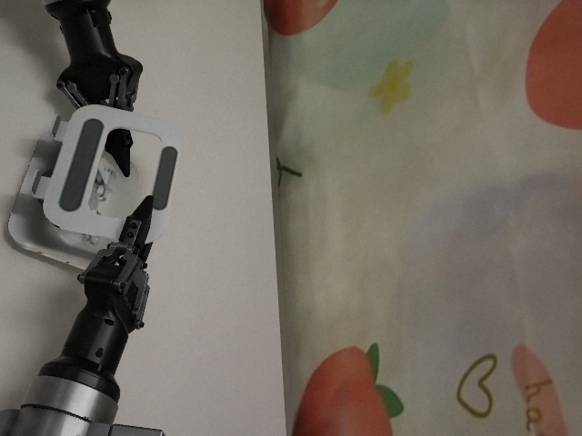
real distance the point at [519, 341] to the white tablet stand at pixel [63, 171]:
18.1 inches
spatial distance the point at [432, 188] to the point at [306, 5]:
14.9 inches
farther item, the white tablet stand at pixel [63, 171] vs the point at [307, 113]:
the point at [307, 113]
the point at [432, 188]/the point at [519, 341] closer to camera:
the point at [519, 341]
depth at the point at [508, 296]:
28.2 inches
